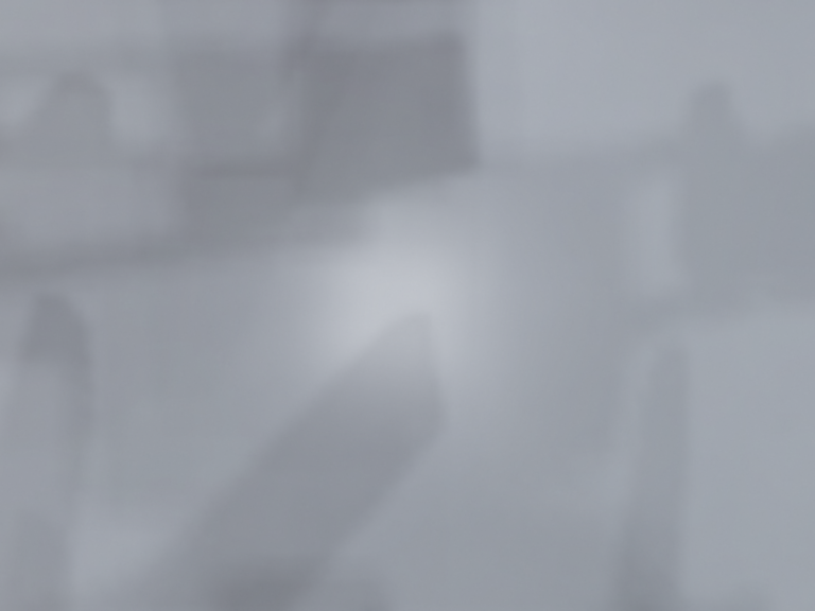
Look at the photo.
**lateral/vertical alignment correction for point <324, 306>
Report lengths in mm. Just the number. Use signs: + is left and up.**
(+20, -38)

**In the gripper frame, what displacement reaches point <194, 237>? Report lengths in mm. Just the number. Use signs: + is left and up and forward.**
(+40, -25, +55)

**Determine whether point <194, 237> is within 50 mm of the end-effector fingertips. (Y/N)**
N.

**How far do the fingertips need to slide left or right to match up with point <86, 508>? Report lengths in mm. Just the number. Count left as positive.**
+57

